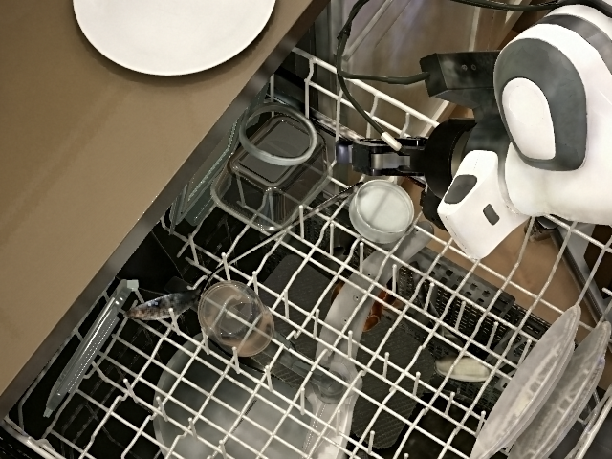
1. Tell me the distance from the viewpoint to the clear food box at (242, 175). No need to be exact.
143 centimeters
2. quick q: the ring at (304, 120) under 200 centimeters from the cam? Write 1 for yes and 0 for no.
1
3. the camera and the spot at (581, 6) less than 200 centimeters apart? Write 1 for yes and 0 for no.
1
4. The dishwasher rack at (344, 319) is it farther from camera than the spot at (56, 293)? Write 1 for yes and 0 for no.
1
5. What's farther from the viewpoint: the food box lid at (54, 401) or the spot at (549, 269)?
the spot at (549, 269)
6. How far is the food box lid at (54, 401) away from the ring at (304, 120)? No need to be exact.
44 centimeters
